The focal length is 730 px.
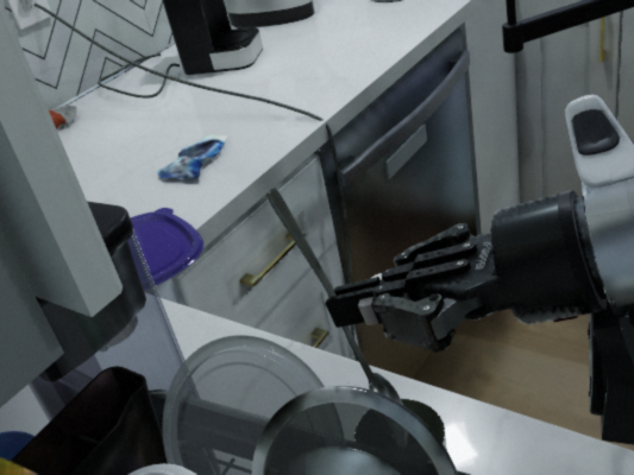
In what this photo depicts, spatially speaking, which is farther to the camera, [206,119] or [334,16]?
[334,16]

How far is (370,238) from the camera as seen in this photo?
1.496 meters

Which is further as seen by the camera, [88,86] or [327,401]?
[88,86]

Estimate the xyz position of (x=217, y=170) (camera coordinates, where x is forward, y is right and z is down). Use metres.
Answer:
(1.177, -0.162, -0.109)

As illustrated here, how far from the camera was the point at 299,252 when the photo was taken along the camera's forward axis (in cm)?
128.9

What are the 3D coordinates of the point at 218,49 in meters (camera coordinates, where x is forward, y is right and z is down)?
(1.536, -0.209, -0.399)

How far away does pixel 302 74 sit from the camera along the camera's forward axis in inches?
57.40

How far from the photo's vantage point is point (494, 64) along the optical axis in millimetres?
1861

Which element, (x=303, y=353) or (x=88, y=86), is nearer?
(x=303, y=353)

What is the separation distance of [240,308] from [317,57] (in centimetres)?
61.1

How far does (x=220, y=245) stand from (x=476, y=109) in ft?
3.126

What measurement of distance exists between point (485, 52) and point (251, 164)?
89.0cm

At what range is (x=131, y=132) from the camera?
4.509 ft

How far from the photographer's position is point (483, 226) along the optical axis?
78.90 inches

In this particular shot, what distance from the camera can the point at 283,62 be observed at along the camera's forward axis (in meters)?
1.535

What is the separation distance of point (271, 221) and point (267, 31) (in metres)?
0.702

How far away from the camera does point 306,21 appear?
5.693ft
